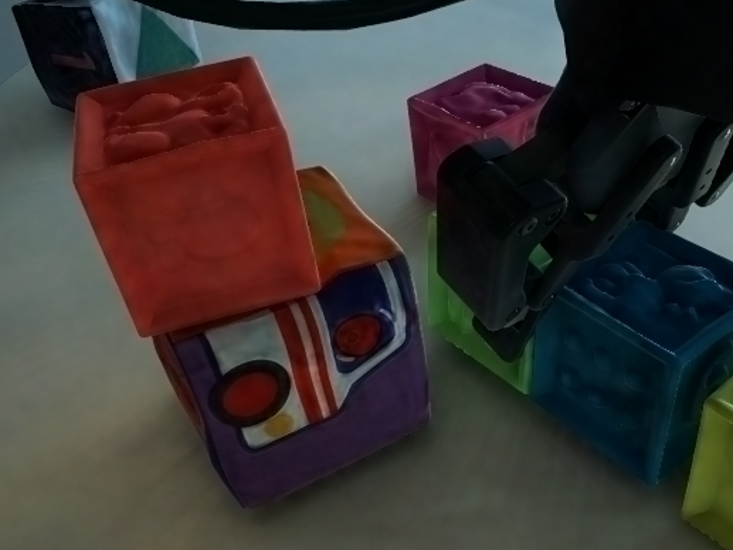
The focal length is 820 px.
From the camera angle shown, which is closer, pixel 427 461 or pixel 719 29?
pixel 719 29

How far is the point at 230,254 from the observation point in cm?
23.2

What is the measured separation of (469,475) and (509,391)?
0.043 m

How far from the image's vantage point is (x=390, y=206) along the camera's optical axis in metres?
0.428

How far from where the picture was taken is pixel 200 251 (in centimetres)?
22.8

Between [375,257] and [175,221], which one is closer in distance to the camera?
[175,221]

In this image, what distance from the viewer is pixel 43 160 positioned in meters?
0.515

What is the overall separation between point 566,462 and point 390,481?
2.43 inches

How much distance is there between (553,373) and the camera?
28.5 cm

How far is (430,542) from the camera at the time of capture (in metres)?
0.264

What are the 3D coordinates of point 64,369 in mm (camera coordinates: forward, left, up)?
(354, 130, -41)

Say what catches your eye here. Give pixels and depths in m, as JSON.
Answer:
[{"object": "red block", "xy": [179, 182], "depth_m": 0.217}]

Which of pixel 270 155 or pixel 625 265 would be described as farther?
pixel 625 265

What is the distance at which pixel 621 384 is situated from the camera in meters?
0.258

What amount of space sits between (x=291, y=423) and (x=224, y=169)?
0.086 meters

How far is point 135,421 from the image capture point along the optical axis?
32.4 centimetres

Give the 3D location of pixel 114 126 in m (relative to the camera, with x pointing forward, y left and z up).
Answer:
(0.233, 0.071, 0.041)

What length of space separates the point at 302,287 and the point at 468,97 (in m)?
0.190
